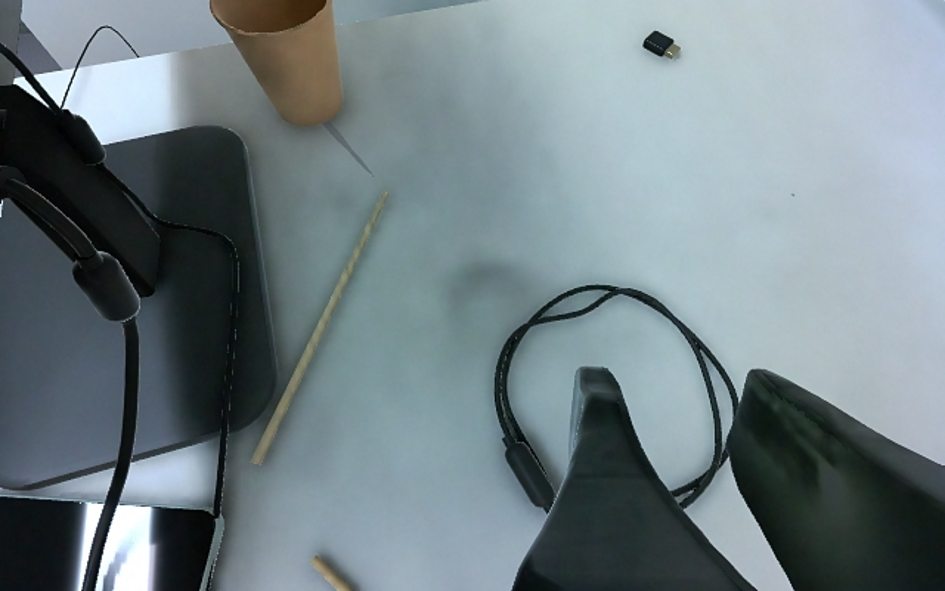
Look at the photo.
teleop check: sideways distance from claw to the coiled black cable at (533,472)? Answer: Left by 1.4 centimeters.
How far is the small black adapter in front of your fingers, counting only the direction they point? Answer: 37.6 centimeters.
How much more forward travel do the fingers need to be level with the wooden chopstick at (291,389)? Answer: 15.4 centimeters.
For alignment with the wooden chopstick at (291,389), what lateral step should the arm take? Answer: Left by 14.9 centimeters.
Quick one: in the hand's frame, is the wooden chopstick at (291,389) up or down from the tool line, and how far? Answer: Down by 10.5 centimeters.
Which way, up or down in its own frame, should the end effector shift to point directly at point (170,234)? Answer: Down.
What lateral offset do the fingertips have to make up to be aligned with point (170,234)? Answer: Left by 24.0 centimeters.
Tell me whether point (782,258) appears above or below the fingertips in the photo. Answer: Above.
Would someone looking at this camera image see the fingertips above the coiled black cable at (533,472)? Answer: Yes.
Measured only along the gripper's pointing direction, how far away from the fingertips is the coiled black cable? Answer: 11.5 centimeters.
